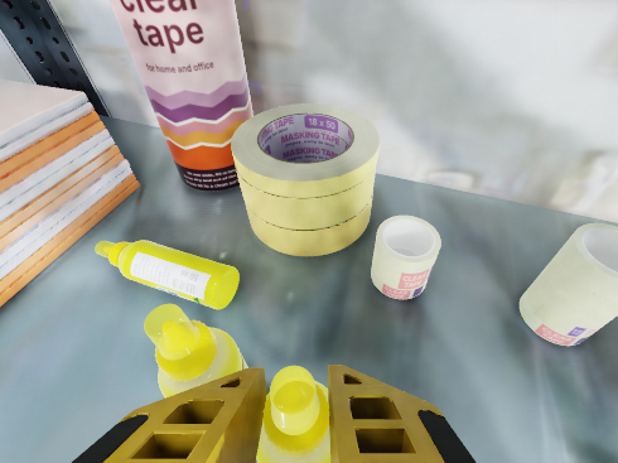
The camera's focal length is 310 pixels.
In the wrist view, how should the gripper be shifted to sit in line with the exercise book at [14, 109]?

24.6 cm left and 8.6 cm up, roughly.

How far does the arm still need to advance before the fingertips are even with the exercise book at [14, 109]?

Something like 19.3 cm.

